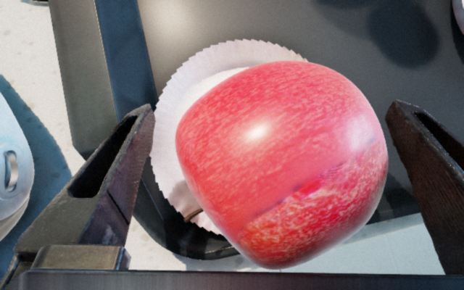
Prompt: is pixel [286, 57] more right than the gripper fingers
Response: yes

Prompt: How far does pixel [174, 104] sit from the gripper fingertips? Answer in a sentence.
Response: It's 6.4 centimetres.

Prompt: How far should you strafe to line up with pixel [280, 35]? Tell me briefly.
Response: 1.0 centimetres right or so.

Prompt: How far forward of the tool tip is pixel [286, 57], along the tool axis? Tell me briefly.
Response: Estimated 4.7 centimetres.

Prompt: Along the line the hand is pointing, how far ahead of the fingertips does pixel [280, 35] lie? Tell me briefly.
Response: Pixel [280, 35]: 6.9 centimetres.

